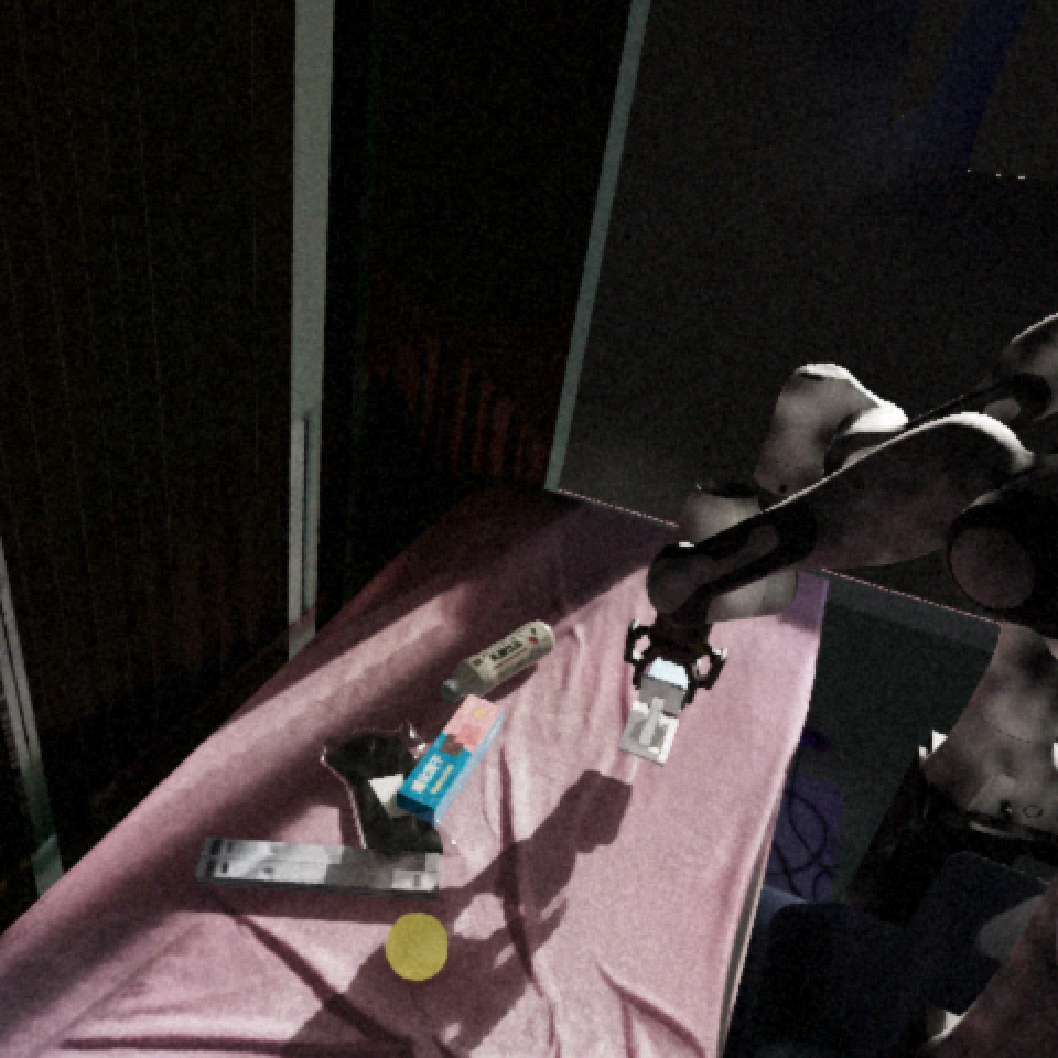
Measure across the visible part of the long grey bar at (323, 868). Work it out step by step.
True span ≈ 28.8 cm
Edge pixels: (198, 860), (438, 877)
Span in pixels = √((438 - 198)² + (877 - 860)²) = 241 px
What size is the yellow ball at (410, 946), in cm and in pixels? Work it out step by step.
True span ≈ 6.6 cm
Edge pixels: (386, 946), (447, 946)
Span in pixels = 447 - 386 = 61 px
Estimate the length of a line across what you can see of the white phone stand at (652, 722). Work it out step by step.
True span ≈ 11.3 cm
Edge pixels: (640, 757), (667, 681)
Span in pixels = √((667 - 640)² + (757 - 681)²) = 81 px
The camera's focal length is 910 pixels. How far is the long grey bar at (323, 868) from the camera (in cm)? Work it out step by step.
Distance = focal length × true span / span in pixels = 910 × 28.8 / 241 = 108.7 cm
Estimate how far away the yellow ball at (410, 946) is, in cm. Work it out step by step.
Distance = focal length × true span / span in pixels = 910 × 6.6 / 61 = 98.5 cm
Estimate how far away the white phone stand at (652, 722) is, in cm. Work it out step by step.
Distance = focal length × true span / span in pixels = 910 × 11.3 / 81 = 127.0 cm
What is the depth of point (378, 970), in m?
1.014
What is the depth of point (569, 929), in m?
1.087
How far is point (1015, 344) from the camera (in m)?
1.103
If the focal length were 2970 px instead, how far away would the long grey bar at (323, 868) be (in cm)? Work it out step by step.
Distance = focal length × true span / span in pixels = 2970 × 28.8 / 241 = 354.9 cm
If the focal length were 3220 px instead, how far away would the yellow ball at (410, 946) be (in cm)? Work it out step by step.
Distance = focal length × true span / span in pixels = 3220 × 6.6 / 61 = 348.4 cm
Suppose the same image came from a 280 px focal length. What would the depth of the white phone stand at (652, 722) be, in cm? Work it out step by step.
Distance = focal length × true span / span in pixels = 280 × 11.3 / 81 = 39.1 cm
